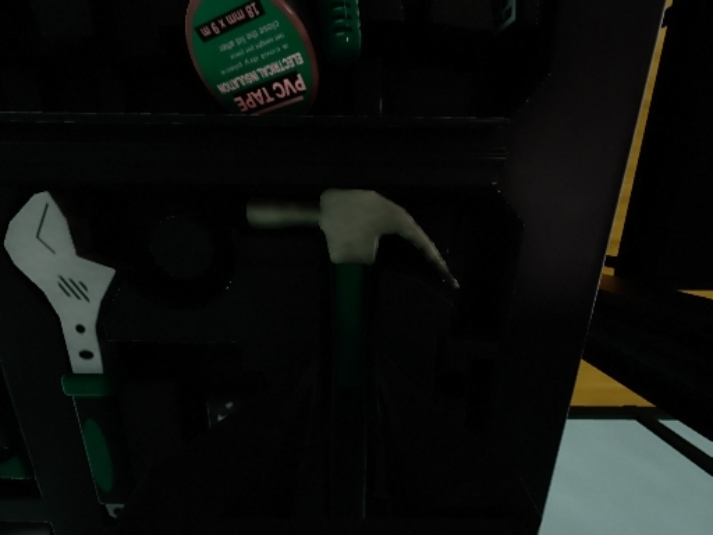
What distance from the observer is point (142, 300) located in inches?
5.11

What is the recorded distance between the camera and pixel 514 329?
6.51 inches

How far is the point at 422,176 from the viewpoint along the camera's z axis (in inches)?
4.66

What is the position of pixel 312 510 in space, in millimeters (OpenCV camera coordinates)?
(-28, 153, 158)

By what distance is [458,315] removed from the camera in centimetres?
15.6

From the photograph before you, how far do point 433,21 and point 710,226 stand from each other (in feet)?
2.046

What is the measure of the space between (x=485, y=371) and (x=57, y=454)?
25.9 centimetres

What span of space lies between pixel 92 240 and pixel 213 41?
4.63 inches

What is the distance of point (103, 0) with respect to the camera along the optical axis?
0.358 feet

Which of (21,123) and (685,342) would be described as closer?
(21,123)

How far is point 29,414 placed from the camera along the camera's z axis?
144 millimetres

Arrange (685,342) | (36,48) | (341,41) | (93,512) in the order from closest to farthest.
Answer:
1. (341,41)
2. (36,48)
3. (93,512)
4. (685,342)

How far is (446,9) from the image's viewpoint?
0.103 metres

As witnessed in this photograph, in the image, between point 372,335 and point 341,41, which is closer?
point 341,41

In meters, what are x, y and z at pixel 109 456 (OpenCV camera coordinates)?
(-0.144, 0.110, 0.146)

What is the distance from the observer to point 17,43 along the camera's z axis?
4.47 inches
